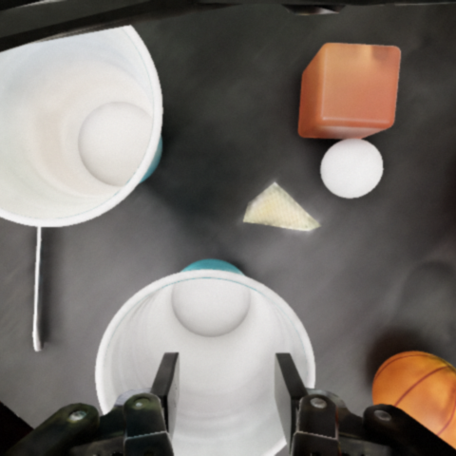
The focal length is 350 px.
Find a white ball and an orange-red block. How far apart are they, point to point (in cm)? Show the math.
White ball: pixel (349, 159), depth ≈ 22.3 cm
Orange-red block: pixel (358, 75), depth ≈ 20.5 cm
Gap across the image ≈ 4.5 cm
Depth gap = 22.3 − 20.5 = 1.8 cm
Straight-line distance = √(gap across the image² + depth gap²) = √(4.5² + 1.8²) = 4.8 cm
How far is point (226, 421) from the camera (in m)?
0.186
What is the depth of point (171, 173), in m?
0.260
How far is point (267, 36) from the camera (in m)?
0.250
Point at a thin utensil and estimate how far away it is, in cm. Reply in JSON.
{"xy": [37, 344], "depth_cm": 25.5}
